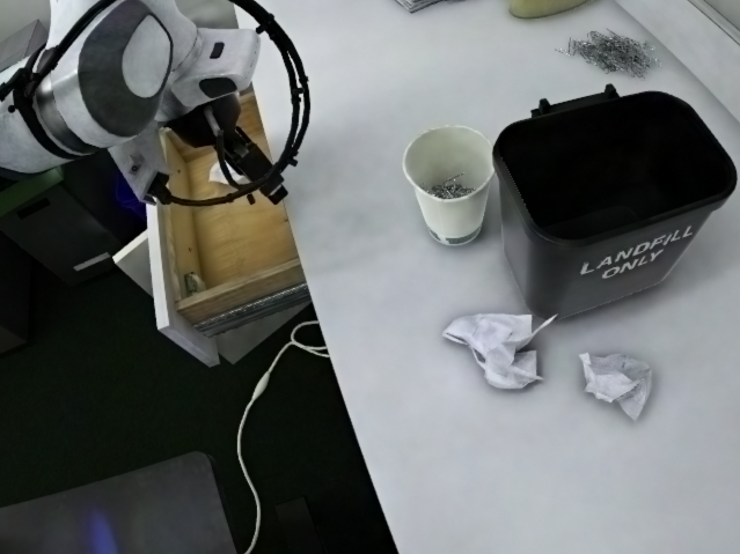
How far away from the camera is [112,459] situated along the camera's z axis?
1380mm

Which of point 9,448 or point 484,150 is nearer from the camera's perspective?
point 484,150

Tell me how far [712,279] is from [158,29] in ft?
1.877

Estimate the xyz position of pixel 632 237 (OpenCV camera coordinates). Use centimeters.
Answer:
(19.0, -2.7, 34.4)

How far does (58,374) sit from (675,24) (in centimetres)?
190.9

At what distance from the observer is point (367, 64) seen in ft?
2.317

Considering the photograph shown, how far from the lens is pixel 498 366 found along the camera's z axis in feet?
1.474

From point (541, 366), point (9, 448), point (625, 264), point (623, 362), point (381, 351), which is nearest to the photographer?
point (625, 264)

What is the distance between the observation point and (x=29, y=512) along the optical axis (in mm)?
591

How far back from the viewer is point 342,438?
4.307ft

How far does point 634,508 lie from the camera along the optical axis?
389 mm

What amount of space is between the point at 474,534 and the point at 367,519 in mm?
886

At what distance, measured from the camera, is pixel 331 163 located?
627mm

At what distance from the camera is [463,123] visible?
24.50 inches

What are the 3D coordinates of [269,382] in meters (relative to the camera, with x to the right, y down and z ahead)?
(-0.281, 0.294, 1.420)

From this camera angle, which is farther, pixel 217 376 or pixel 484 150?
pixel 217 376

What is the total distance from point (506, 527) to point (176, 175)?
715 mm
